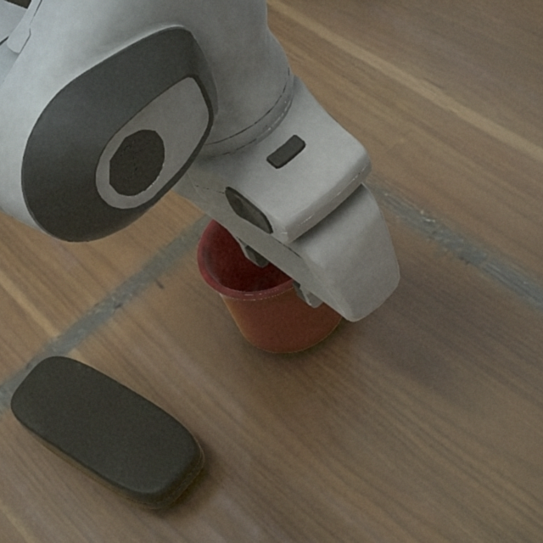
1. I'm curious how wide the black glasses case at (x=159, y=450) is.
6.4 cm
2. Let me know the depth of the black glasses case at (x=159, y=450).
77.3 cm
